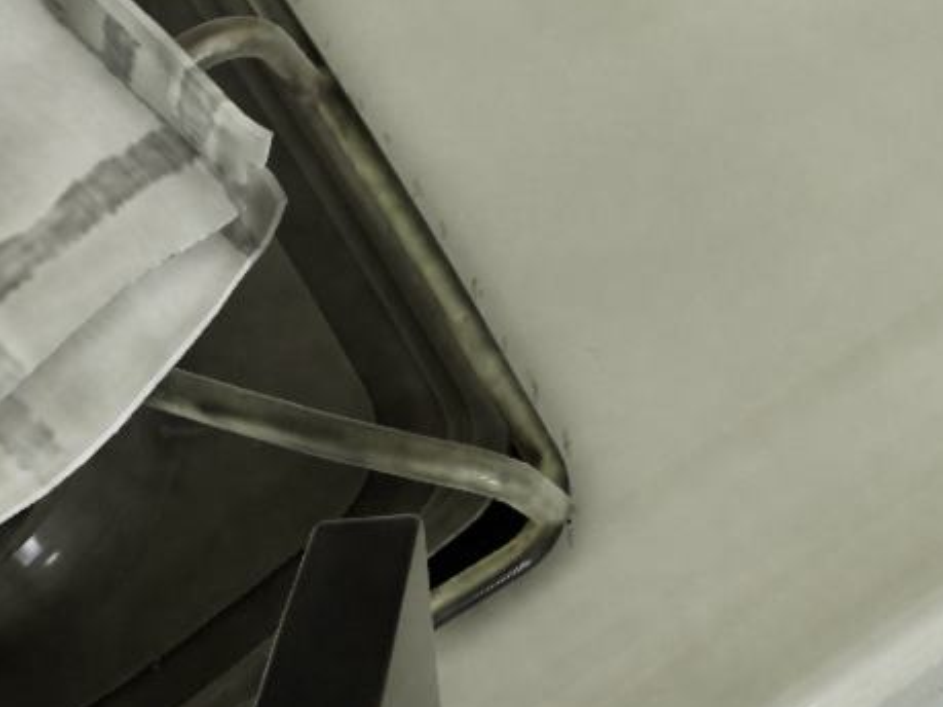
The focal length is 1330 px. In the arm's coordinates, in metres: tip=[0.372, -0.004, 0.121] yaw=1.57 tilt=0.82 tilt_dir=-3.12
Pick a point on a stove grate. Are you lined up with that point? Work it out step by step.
Stove grate: at (313, 83)
Where the gripper would land if lowered straight down: (666, 701)
Gap right in the image ~ -0.069 m
Gap up in the image ~ 0.120 m
Image right, in the arm's axes = (cos(yaw), sin(yaw)) = (cos(1.57), sin(1.57)) = (0.001, 1.000)
Image up, in the arm's axes = (-sin(yaw), cos(yaw)) = (-1.000, 0.001)
Move = gap right * image right + gap up * image up = -0.069 * (0.001, 1.000) + 0.120 * (-1.000, 0.001) = (-0.120, -0.069) m
Goal = tip + move = (0.372, -0.004) + (-0.120, -0.069) = (0.252, -0.073) m
Distance to move = sqrt((-0.120)**2 + (-0.069)**2) = 0.138 m
Lined up (within 0.02 m)? 0.138 >= 0.02, so no
